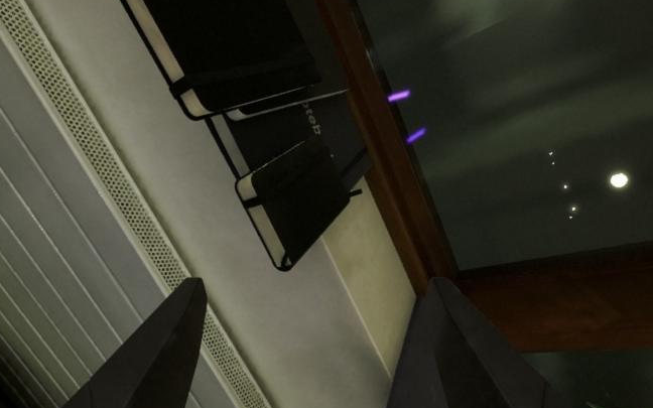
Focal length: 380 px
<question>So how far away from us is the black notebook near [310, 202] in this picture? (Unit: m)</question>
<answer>0.277</answer>
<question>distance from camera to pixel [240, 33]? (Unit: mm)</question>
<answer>239</answer>
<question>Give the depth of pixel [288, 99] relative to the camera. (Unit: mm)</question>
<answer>295</answer>
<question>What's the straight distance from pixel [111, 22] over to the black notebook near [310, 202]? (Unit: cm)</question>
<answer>25.0</answer>
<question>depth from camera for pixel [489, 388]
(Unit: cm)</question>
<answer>7.4</answer>
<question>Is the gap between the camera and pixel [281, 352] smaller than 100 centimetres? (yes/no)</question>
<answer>yes</answer>
